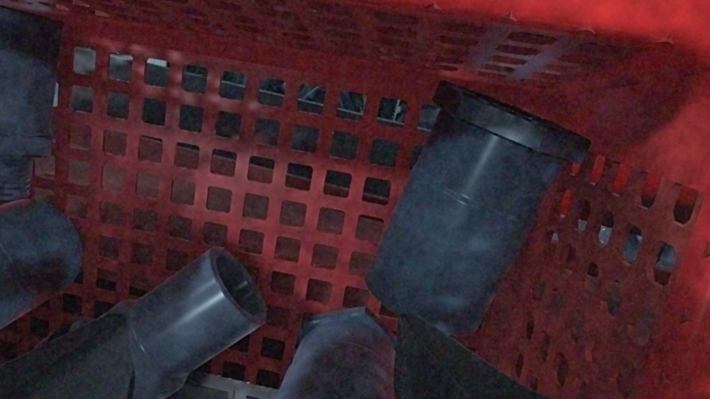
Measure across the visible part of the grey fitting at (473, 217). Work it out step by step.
Physical size ≈ 3.2 cm
Edge pixels: (402, 189), (525, 238)
Size in the image = √((525 − 402)² + (238 − 189)²) = 132 px
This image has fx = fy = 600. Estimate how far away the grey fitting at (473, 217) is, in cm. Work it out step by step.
Distance = focal length × physical size ÷ size in the image = 600 × 3.2 ÷ 132 = 14.5 cm
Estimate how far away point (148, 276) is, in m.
0.200
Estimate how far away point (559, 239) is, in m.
0.154
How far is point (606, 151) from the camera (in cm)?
13.6
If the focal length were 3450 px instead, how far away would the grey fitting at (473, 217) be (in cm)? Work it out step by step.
Distance = focal length × physical size ÷ size in the image = 3450 × 3.2 ÷ 132 = 83.6 cm
